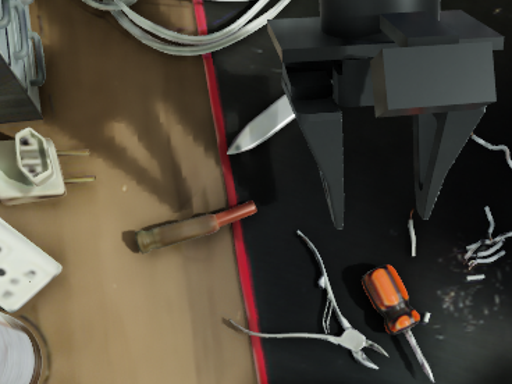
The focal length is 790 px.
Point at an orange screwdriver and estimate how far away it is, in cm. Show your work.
Position in the image: (377, 281)
Endpoints: (374, 268), (434, 383)
Size in pixels = sqrt((434 - 374)^2 + (383 - 268)^2) = 130 px
Real size: about 8.4 cm
Depth = focal length * real size / size in pixels = 790 * 8.4 / 130 = 51.0 cm
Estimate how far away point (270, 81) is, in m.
0.535
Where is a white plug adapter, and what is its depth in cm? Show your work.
Position in the image: (18, 178)
Endpoints: (35, 132), (48, 198)
Size in pixels = sqrt((48 - 35)^2 + (198 - 132)^2) = 67 px
Real size: about 4.2 cm
Depth = focal length * real size / size in pixels = 790 * 4.2 / 67 = 49.5 cm
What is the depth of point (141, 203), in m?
0.511
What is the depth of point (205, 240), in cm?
51.4
